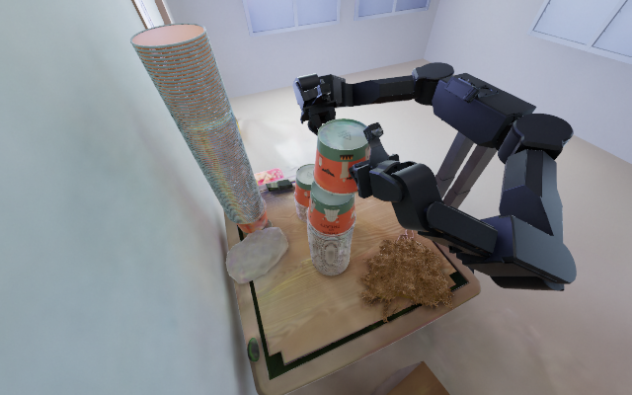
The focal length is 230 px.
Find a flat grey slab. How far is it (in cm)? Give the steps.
Location: (241, 263)
Endpoints: (230, 275), (283, 233)
Apparent size = sqrt((283 - 230)**2 + (275 - 233)**2) = 68 px
Physical size ~ 27.5 cm
Depth = focal length * physical size / apparent size = 230 * 27.5 / 68 = 93.0 cm
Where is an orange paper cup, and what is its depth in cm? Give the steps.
Location: (333, 216)
Endpoints: (309, 217), (354, 217)
Apparent size = 354 - 309 = 45 px
Physical size ~ 14.1 cm
Depth = focal length * physical size / apparent size = 230 * 14.1 / 45 = 72.1 cm
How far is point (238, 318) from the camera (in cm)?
102.6
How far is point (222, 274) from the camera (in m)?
1.002
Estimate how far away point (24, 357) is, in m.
0.224
